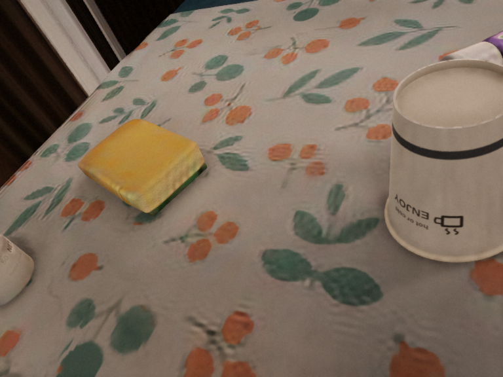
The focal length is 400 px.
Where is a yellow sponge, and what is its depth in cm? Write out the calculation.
Position in the image: (135, 164)
Edges: (112, 192), (176, 134)
Span in the image = sqrt((176 - 112)^2 + (192 - 134)^2) = 86 px
True span: about 7.3 cm
Distance from the camera = focal length * true span / span in the image = 400 * 7.3 / 86 = 34.0 cm
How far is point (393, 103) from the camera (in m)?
0.188
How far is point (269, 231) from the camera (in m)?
0.273
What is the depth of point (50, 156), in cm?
45.3
